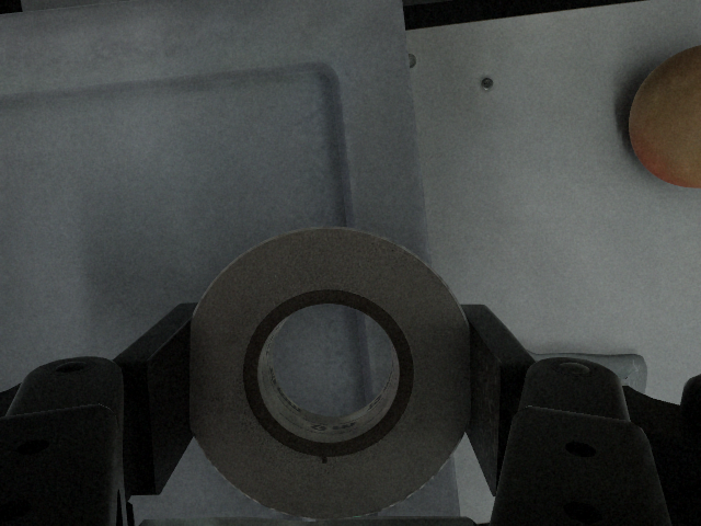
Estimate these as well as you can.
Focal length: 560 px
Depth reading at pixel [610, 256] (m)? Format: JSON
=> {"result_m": 0.332}
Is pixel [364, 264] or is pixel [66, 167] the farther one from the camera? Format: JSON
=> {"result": "pixel [66, 167]"}
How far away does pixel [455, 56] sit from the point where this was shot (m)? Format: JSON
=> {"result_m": 0.335}
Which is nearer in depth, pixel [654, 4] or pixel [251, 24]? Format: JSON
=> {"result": "pixel [251, 24]"}
